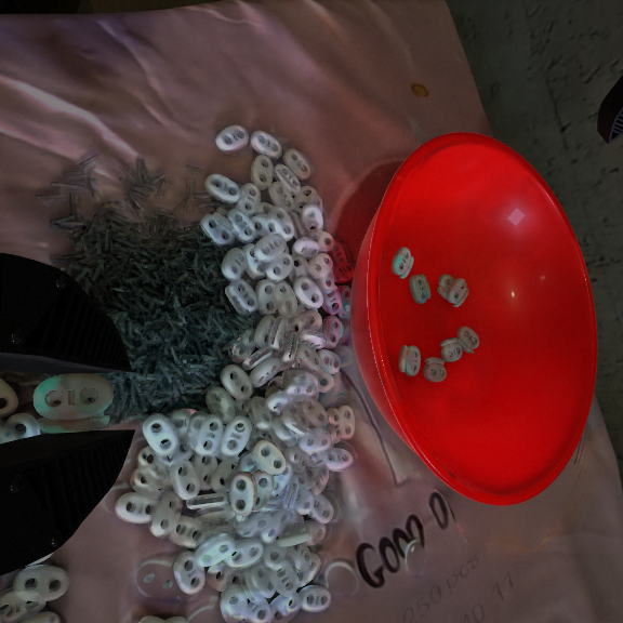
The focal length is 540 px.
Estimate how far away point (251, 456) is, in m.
0.303
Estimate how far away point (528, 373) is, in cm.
46.5
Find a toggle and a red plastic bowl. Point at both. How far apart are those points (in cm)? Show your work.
Toggle: at (81, 388), depth ≈ 17.3 cm
Red plastic bowl: at (537, 321), depth ≈ 47.6 cm
Gap in the image plane ≈ 25.2 cm
Depth gap = 47.6 - 17.3 = 30.3 cm
Straight-line distance = √(gap in the image plane² + depth gap²) = √(25.2² + 30.3²) = 39.4 cm
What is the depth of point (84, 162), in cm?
28.5
